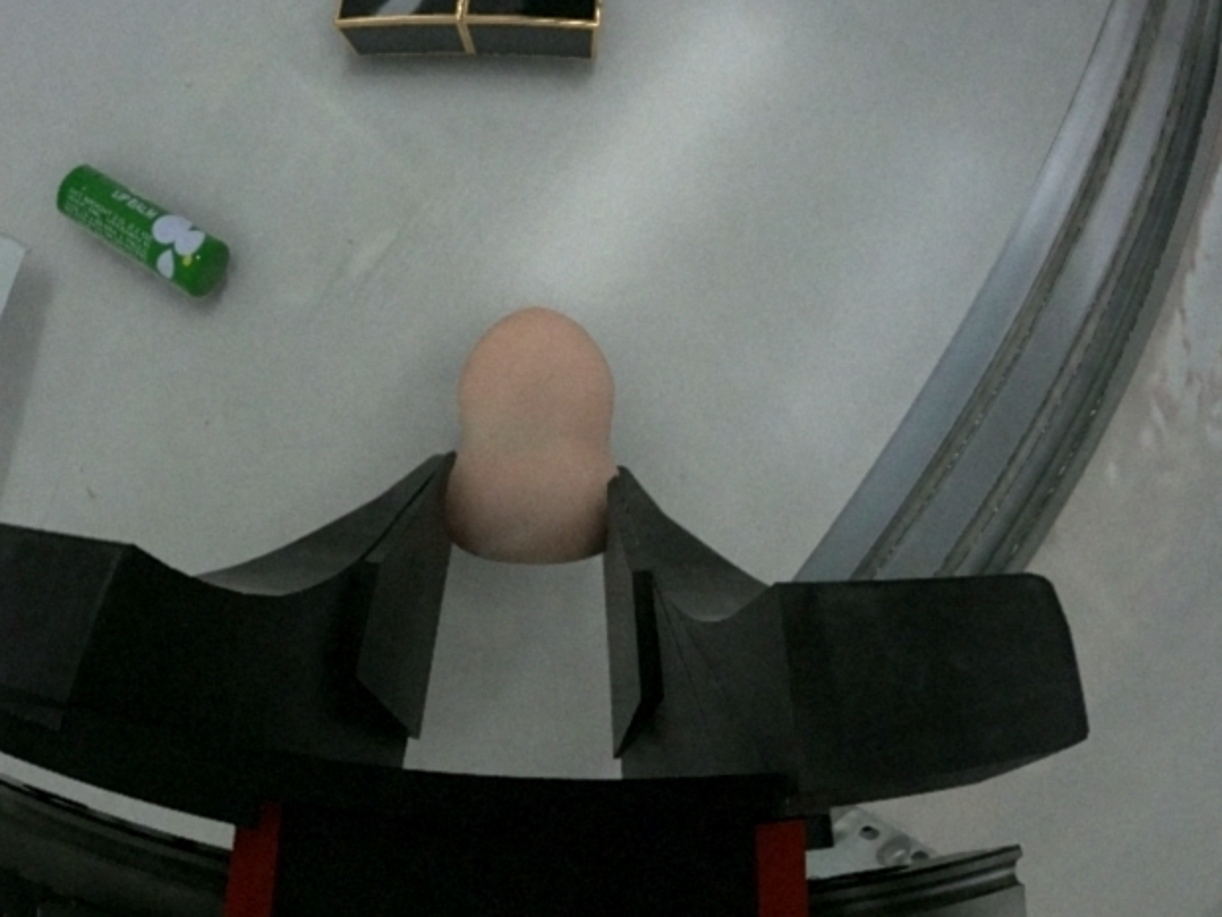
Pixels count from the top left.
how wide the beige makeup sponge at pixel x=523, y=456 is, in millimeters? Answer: 31 millimeters.
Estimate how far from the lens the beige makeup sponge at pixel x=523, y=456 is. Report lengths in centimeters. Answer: 12.6 centimeters.
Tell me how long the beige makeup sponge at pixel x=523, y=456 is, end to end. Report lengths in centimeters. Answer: 5.2 centimeters.
